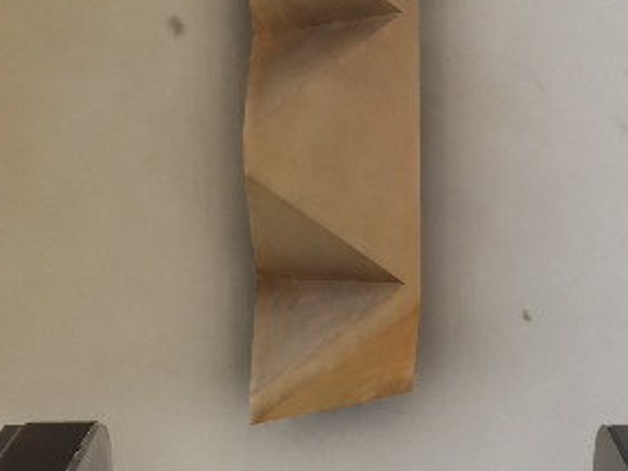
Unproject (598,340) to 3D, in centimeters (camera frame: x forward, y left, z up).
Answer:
(16.8, -3.9, -1.4)

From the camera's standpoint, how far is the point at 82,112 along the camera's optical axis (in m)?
0.169

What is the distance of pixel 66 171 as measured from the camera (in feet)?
0.556

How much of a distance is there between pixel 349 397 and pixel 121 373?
33mm

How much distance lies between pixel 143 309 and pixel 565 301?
0.188ft

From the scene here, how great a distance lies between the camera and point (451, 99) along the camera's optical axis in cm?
16.8

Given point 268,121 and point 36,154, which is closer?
point 268,121

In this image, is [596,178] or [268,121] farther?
[596,178]

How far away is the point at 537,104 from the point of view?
0.167 m

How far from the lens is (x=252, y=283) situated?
0.169m

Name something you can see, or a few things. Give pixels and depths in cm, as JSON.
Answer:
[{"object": "angular wooden block", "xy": [353, 202], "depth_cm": 14.7}]

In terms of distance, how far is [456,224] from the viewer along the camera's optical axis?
6.63 inches

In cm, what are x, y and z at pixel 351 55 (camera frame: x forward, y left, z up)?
(14.6, -0.4, 2.1)

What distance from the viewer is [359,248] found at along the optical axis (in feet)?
0.482

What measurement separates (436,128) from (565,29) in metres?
0.022

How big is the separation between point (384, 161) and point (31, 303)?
0.055 meters

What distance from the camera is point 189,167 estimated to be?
0.169 m

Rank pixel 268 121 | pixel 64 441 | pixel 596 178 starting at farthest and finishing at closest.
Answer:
pixel 596 178, pixel 268 121, pixel 64 441
